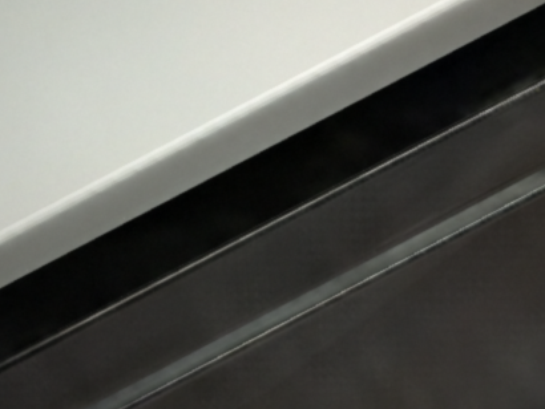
1. Need depth of the point at <382, 222> from the camera.
A: 262 millimetres
B: 475 millimetres
B: 475 millimetres
2. Tell me which of the point at <5, 237> and the point at <523, 250> is more distant from the lens.
A: the point at <523, 250>
B: the point at <5, 237>
A: the point at <523, 250>
3. Between the point at <93, 356> and the point at <523, 250>, how far is it?
A: 368 millimetres
B: 188 millimetres
B: 188 millimetres
4. What's the depth of the point at <229, 94> in this frame?
A: 184 millimetres
B: 372 millimetres
B: 372 millimetres
5. Checking: how far is the point at <229, 94> from the point at <153, 129>?
15 millimetres
6. At what distance from the camera does the point at <118, 339> appear?
A: 229 millimetres
B: 455 millimetres
B: 455 millimetres
7. What is the distance between the point at <118, 339> and the point at <5, 237>, measured point to point?
A: 12 millimetres
B: 46 millimetres
C: 24 millimetres
D: 88 millimetres
D: 88 millimetres
